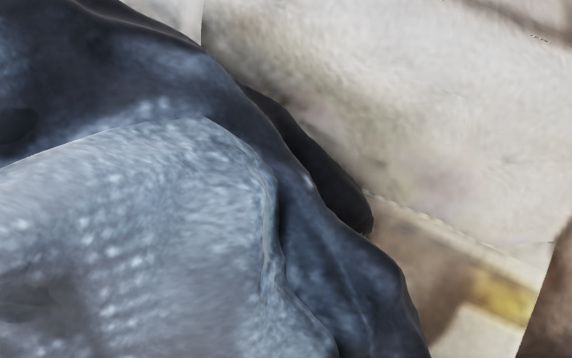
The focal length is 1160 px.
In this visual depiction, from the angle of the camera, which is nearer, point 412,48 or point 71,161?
point 71,161

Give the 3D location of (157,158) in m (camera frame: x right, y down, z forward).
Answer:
(-0.032, -0.005, 0.292)

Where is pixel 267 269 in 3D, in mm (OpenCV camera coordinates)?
(-5, 22, 279)

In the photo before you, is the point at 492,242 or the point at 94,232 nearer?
the point at 94,232

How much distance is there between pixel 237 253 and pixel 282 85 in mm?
110

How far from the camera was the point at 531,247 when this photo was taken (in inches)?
14.31

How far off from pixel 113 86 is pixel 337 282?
0.092 meters

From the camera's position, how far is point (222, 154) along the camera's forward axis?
290 mm

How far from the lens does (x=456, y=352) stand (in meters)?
0.357

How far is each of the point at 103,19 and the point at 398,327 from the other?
0.133 m

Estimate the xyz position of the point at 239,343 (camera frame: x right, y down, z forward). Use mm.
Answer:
(-11, 38, 270)

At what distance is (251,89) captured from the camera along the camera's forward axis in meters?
0.365

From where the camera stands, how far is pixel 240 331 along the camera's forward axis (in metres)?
0.270

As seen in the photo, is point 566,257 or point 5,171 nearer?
point 5,171

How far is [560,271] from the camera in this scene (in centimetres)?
36.9

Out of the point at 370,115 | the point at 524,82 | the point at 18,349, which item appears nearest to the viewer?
the point at 18,349

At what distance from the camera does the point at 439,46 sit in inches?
13.39

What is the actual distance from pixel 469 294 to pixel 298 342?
100mm

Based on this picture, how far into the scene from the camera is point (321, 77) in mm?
360

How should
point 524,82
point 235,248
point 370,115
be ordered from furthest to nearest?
point 370,115
point 524,82
point 235,248

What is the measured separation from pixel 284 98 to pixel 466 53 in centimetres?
6.6

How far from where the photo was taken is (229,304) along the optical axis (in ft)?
0.883
